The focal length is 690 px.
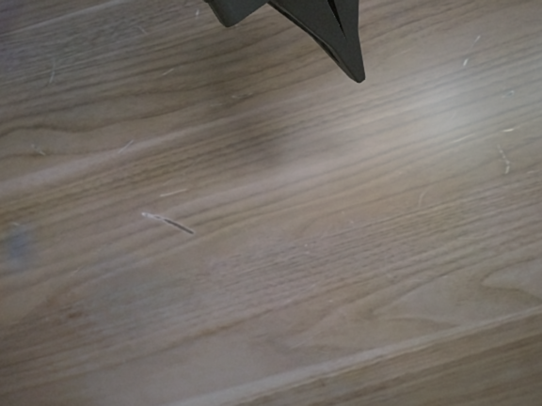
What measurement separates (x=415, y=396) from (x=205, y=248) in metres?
0.164

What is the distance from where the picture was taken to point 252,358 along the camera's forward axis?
44.7 cm

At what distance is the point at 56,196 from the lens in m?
0.475

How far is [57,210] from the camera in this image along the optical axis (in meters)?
0.474

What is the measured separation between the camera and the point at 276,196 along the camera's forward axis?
1.509 ft

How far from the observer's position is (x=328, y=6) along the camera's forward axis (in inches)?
13.11

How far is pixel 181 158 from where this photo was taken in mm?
470

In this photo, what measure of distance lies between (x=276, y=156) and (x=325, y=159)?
33 mm

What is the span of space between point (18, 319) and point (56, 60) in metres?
0.182

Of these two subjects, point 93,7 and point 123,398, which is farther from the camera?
point 93,7

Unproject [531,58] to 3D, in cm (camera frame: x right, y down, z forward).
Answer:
(17.1, -9.5, 45.6)

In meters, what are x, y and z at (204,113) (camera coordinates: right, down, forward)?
(-0.045, -0.062, 0.473)

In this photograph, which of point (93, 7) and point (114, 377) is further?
point (93, 7)

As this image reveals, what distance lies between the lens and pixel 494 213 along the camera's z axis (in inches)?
17.49

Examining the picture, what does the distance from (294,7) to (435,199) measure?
18.1 centimetres

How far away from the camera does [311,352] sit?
0.443 metres

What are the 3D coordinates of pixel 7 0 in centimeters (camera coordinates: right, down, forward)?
(-19.2, -14.7, 50.0)

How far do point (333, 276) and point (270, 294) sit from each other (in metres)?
0.043

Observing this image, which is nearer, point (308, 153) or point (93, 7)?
point (308, 153)

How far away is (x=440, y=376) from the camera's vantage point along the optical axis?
17.07 inches

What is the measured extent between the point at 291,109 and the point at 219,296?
0.441 feet
